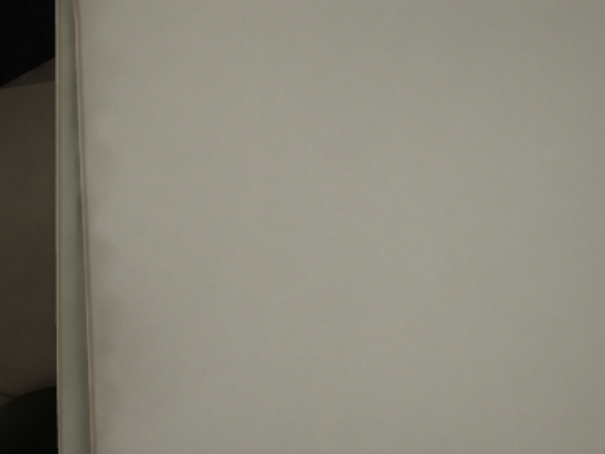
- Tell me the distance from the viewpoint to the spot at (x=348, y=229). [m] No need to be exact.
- 0.15 m
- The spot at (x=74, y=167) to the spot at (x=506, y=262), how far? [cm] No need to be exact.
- 7 cm
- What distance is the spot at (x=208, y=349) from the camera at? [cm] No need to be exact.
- 16 cm
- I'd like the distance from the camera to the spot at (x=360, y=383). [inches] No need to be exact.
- 6 in
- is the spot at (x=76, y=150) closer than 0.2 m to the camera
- yes
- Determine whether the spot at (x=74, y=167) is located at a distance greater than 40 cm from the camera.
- no
